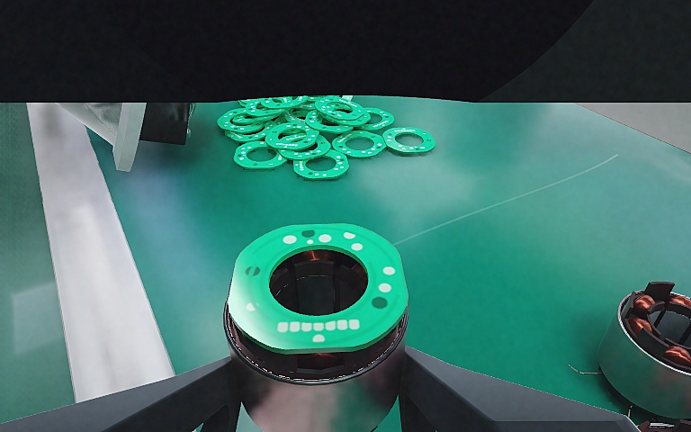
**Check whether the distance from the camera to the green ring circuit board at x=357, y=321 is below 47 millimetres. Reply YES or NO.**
NO

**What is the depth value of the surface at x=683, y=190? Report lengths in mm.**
approx. 337 millimetres

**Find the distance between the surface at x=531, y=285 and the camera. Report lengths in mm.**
approx. 265 millimetres

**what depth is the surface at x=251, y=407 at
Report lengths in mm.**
approx. 119 millimetres

